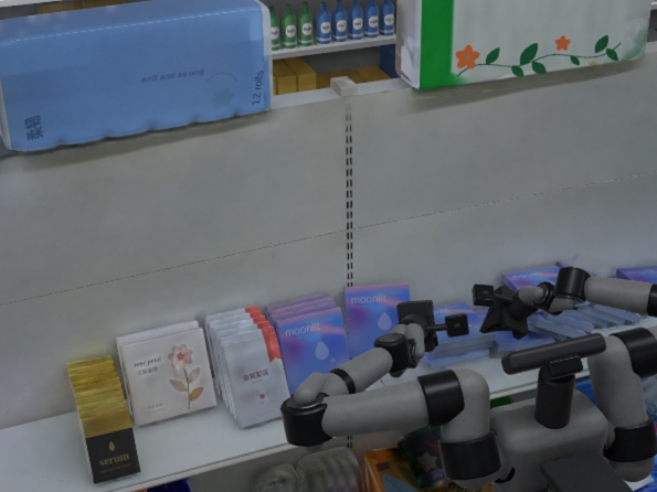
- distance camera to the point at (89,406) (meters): 2.03
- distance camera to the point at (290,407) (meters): 1.77
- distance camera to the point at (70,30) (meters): 1.85
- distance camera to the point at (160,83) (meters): 1.95
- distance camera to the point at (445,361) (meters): 2.33
